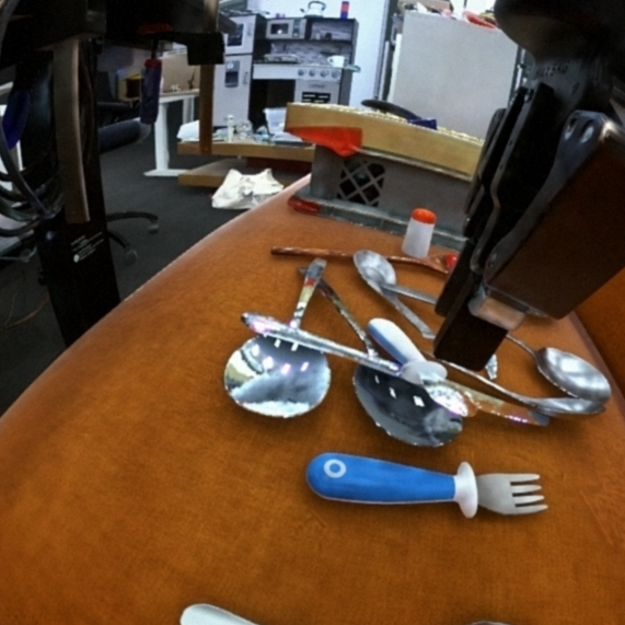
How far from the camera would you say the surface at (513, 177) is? 9.7 cm
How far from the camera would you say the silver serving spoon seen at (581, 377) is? 26.9 cm
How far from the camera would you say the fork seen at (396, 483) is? 16.0 cm
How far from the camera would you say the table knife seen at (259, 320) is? 24.8 cm
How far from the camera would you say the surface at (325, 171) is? 50.6 cm
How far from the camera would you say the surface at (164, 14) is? 33.6 cm
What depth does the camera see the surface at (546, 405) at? 23.8 cm
